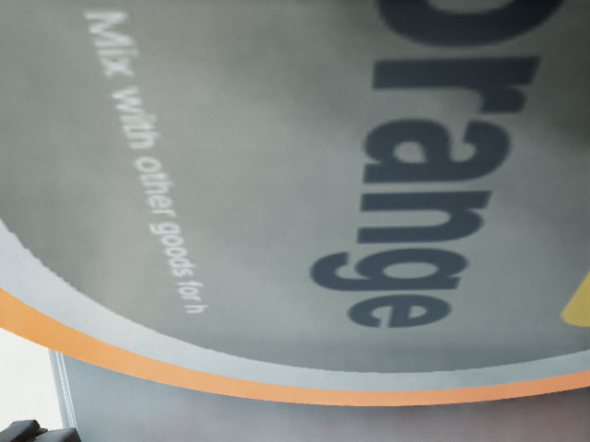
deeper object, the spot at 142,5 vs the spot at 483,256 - the spot at 483,256
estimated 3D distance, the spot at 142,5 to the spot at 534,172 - 3.2cm
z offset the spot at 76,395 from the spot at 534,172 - 6.6cm
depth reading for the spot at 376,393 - 9.6cm
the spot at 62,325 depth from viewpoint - 7.7cm
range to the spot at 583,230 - 6.1cm
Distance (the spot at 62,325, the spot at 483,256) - 4.6cm
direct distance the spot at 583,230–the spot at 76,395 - 9.1cm
